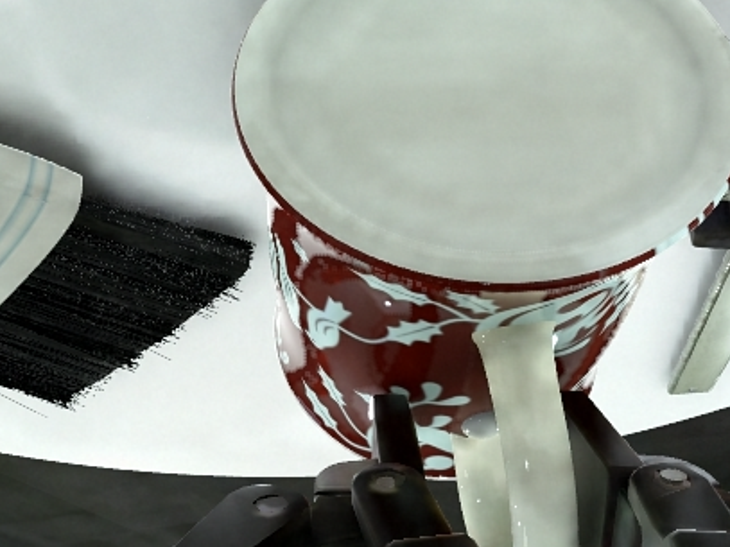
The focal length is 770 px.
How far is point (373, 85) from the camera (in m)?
0.141
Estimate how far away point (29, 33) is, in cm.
18.7
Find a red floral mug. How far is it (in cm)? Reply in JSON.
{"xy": [402, 169], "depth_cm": 13.1}
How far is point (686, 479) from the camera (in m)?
0.122
